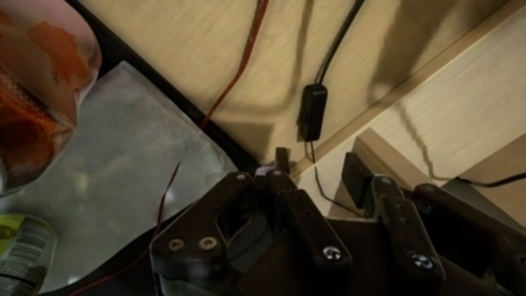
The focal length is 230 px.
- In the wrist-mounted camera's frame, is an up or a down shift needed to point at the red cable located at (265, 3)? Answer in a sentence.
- In image space, the end effector points at the red cable located at (265, 3) after moving up.
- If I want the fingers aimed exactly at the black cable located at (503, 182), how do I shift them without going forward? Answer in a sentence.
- To line the gripper up with the black cable located at (503, 182), it should move 9.1 in to the right and 2.5 in down.
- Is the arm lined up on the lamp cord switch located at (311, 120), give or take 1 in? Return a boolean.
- true
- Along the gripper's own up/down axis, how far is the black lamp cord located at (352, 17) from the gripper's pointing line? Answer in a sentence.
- In the gripper's frame, the black lamp cord located at (352, 17) sits relative to its pointing line, up or down, at 3.8 in up.
